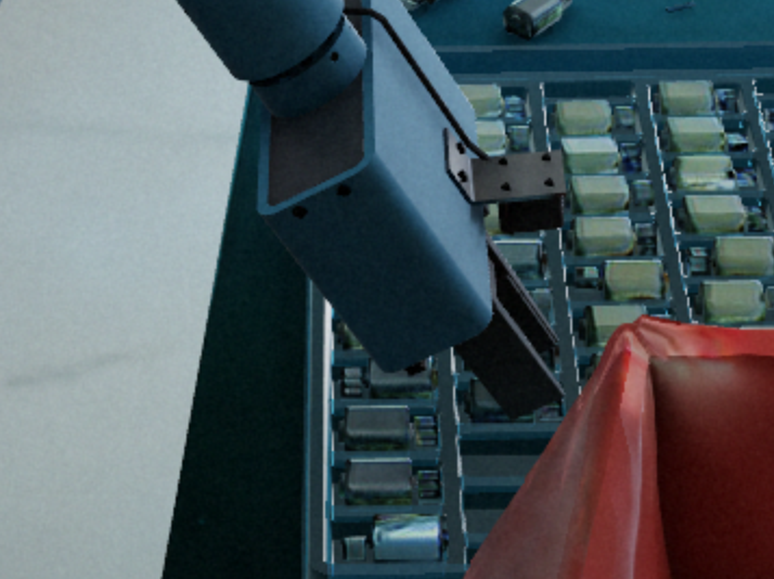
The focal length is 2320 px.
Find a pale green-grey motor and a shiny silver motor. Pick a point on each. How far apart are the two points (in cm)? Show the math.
Pale green-grey motor: at (733, 302), depth ≈ 96.4 cm
Shiny silver motor: at (397, 541), depth ≈ 85.5 cm
Offset across the image ≈ 16.7 cm
Depth offset = 96.4 - 85.5 = 10.9 cm
Straight-line distance = √(offset across the image² + depth offset²) = √(16.7² + 10.9²) = 19.9 cm
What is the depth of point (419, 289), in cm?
80.1
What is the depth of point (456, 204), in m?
0.83
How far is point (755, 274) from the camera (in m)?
0.99
